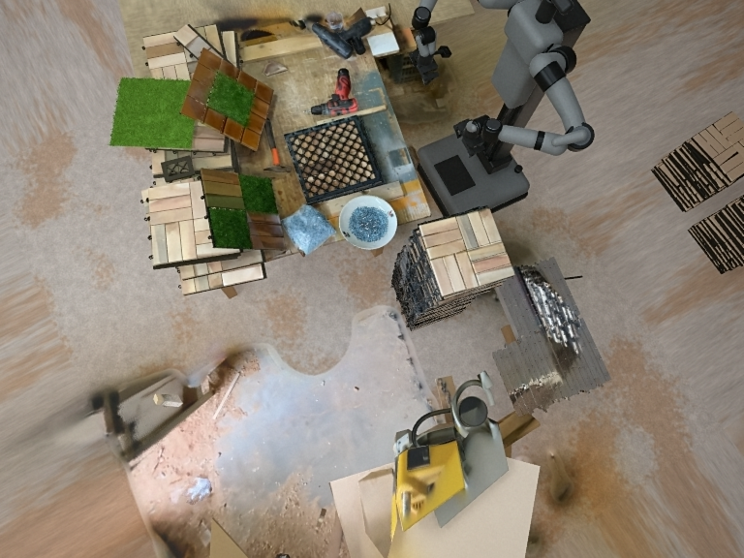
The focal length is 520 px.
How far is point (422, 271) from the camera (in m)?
2.089
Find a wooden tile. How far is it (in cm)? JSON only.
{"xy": [470, 263], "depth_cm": 198.7}
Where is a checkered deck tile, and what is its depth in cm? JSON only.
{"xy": [238, 230], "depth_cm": 188.2}
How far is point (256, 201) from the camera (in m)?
1.978
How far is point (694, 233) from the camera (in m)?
2.971
